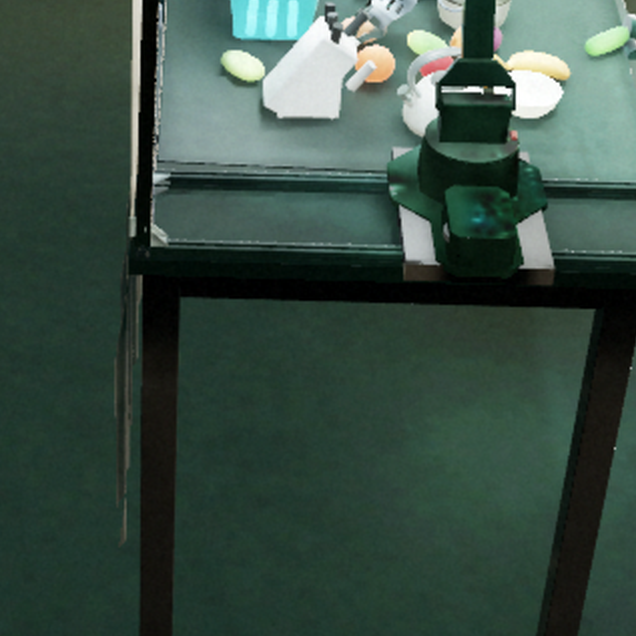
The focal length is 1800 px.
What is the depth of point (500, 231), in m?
2.231
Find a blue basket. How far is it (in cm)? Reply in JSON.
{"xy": [259, 13], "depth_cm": 275.8}
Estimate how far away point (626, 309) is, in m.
2.368
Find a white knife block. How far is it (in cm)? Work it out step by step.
Location: (287, 87)
Edge pixels: (285, 116), (352, 36)
Apparent size = sqrt((352 - 285)^2 + (116 - 36)^2) = 104 px
True size ≈ 15.0 cm
Depth = focal length * true size / apparent size = 1800 * 15.0 / 104 = 259.6 cm
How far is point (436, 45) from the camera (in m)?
2.730
